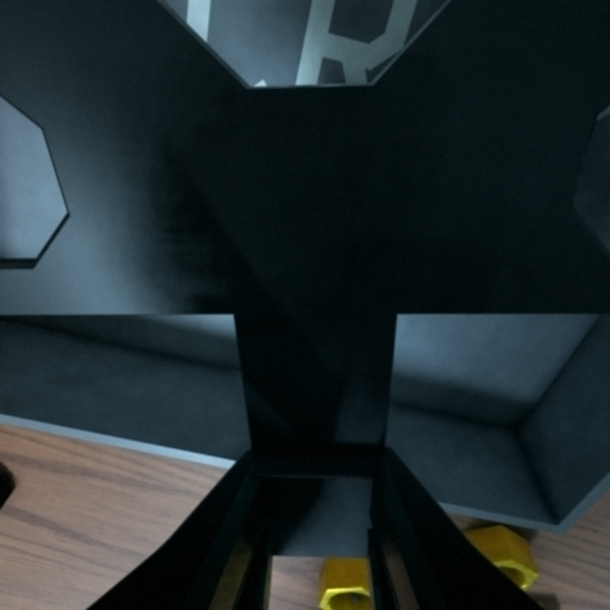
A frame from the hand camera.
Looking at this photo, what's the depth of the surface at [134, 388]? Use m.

It's about 0.14 m away.

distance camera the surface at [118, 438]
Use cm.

About 12 cm from the camera.

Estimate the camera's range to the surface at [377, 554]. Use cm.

That's 8 cm.

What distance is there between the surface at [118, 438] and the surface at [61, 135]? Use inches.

roughly 4 in

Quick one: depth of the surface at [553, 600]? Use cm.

It's roughly 24 cm from the lens.

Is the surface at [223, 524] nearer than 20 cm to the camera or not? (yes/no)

Yes

